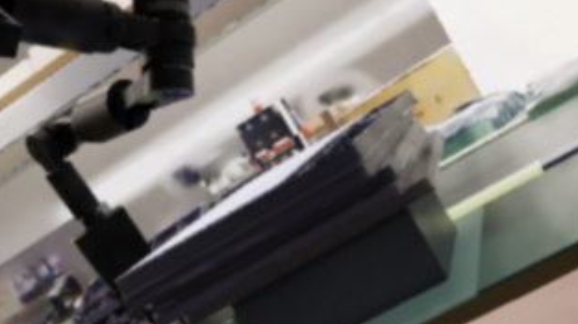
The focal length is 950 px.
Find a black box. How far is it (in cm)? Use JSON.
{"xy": [310, 295], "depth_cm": 118.9}
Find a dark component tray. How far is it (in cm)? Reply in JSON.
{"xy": [97, 317], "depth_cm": 201.9}
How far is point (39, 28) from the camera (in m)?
1.11
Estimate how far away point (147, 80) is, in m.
1.24
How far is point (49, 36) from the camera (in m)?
1.13
